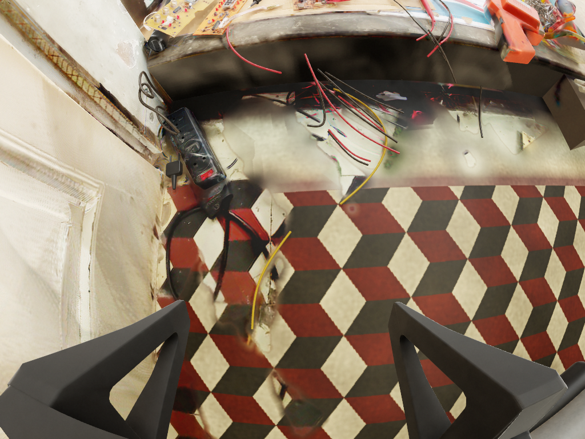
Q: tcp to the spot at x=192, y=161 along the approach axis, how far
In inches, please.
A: 14.9 inches
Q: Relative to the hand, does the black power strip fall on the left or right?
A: left
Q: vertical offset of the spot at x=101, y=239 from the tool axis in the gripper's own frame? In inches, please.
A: down: 2.7 inches
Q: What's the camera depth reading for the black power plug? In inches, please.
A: 19.1 inches
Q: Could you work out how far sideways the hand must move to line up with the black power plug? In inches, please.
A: left: 8.4 inches
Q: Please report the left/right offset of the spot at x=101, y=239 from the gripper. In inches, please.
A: left: 10.1 inches
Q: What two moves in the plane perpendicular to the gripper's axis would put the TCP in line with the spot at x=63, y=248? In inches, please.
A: left: 10.5 inches and down: 1.9 inches
